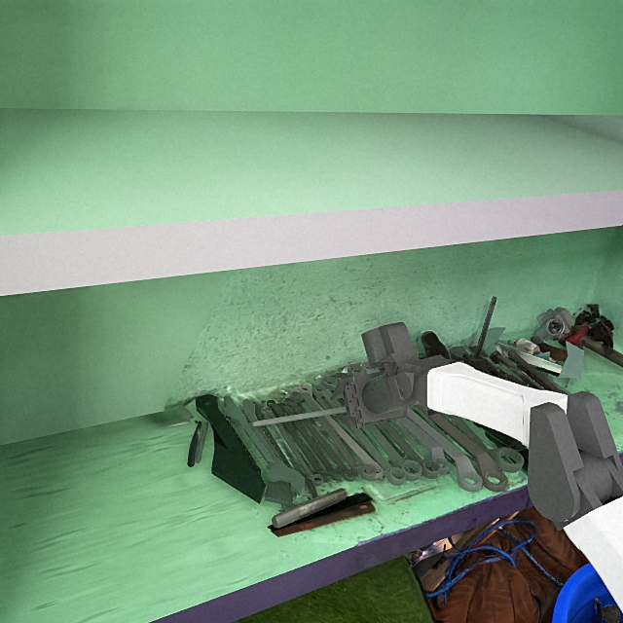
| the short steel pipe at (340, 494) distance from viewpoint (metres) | 1.039 |
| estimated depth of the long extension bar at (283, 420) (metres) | 1.162 |
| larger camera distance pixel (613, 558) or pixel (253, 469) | pixel (253, 469) |
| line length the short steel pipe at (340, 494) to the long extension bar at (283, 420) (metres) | 0.176 |
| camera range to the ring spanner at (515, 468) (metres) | 1.133 |
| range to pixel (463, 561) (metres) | 1.456 |
